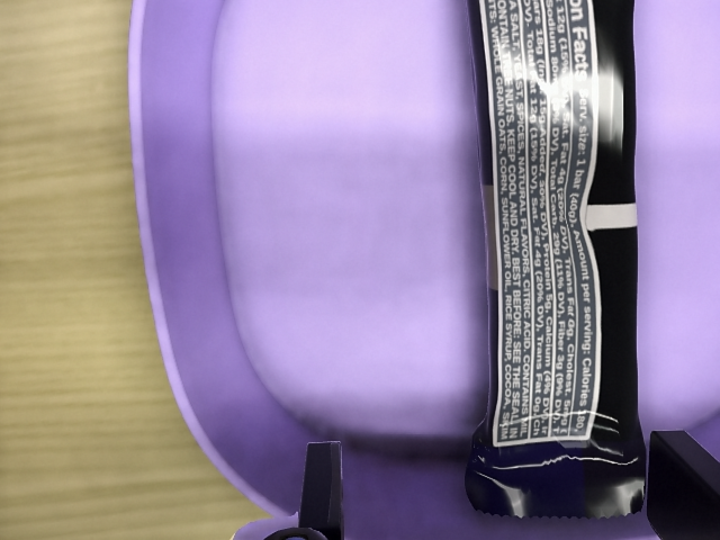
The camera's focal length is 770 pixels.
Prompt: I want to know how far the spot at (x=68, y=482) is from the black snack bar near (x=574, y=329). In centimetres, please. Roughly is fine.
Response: Close to 15 cm.

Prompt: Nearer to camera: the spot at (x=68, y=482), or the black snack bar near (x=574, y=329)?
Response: The closer one is the black snack bar near (x=574, y=329).

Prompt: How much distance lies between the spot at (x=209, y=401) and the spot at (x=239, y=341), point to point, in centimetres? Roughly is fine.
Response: About 2 cm.

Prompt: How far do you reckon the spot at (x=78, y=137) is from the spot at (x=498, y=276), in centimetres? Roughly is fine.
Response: 12 cm

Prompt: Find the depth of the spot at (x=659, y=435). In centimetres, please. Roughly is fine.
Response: It's about 16 cm away.

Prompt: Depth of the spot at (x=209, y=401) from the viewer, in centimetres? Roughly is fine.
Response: Maybe 19 cm.

